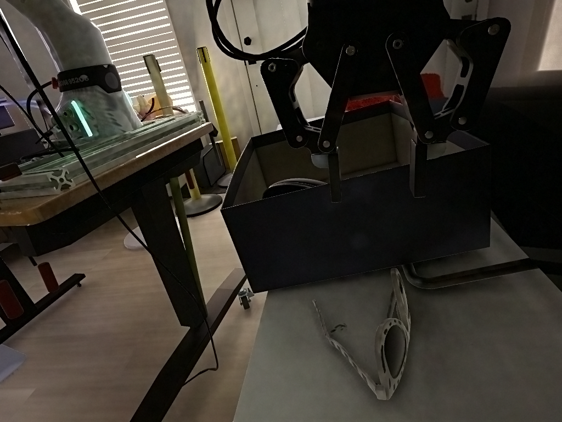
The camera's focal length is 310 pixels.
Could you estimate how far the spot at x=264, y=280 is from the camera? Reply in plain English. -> The spot at x=264, y=280 sits 36.0 cm from the camera.
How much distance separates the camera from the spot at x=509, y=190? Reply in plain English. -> The distance between the lens and the spot at x=509, y=190 is 31.0 cm.
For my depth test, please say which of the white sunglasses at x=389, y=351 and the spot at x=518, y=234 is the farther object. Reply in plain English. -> When the white sunglasses at x=389, y=351 and the spot at x=518, y=234 are compared by camera distance, the farther is the spot at x=518, y=234.
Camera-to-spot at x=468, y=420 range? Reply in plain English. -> In camera coordinates, the spot at x=468, y=420 has a depth of 21.0 cm.
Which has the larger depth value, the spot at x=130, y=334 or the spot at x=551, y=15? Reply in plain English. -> Between the spot at x=130, y=334 and the spot at x=551, y=15, the more distant from the lens is the spot at x=130, y=334.
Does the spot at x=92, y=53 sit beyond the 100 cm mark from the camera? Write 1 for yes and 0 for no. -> 0
